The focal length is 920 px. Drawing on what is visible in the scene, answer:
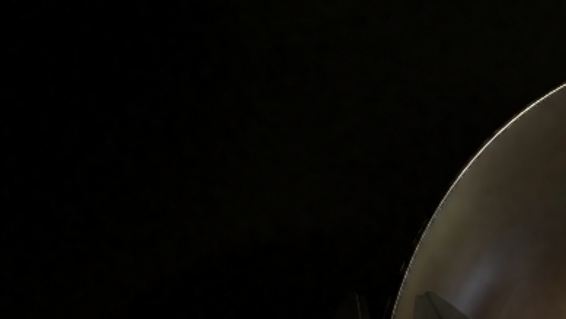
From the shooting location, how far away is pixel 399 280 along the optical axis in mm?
113

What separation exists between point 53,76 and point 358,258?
77 millimetres

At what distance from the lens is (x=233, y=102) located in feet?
0.675

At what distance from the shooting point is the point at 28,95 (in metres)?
0.200

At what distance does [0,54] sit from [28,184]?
0.101 feet

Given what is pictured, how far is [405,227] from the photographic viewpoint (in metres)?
0.200

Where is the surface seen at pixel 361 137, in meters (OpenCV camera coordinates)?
(0.018, -0.005, 0.206)

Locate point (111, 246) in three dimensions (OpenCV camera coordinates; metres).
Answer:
(-0.035, 0.018, 0.190)

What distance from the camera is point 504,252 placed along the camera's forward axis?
0.153 metres

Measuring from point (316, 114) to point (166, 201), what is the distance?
0.128ft

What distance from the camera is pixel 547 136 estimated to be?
0.140 m

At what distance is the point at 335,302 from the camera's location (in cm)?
19.2

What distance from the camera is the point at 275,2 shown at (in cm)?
21.7

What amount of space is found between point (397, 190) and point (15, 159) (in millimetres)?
81

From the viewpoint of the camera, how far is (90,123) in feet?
0.655

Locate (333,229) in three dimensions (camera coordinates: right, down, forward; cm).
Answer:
(1.1, 1.5, 19.8)
